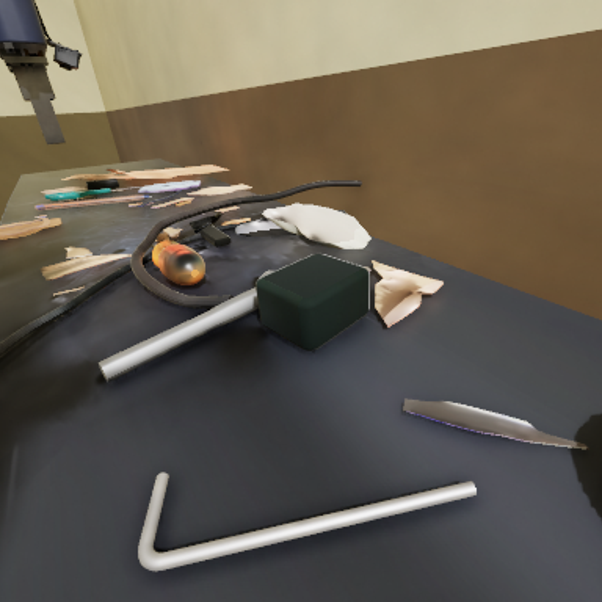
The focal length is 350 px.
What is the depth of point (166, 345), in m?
0.19
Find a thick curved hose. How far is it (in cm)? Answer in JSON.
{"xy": [213, 206], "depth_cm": 37.6}
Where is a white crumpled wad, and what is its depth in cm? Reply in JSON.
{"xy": [328, 228], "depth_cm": 33.8}
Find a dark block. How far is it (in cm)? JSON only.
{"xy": [308, 289], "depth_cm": 18.8}
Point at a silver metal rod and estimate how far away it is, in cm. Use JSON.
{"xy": [112, 367], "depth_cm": 17.4}
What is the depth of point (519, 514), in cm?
11.2
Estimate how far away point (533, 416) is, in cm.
14.6
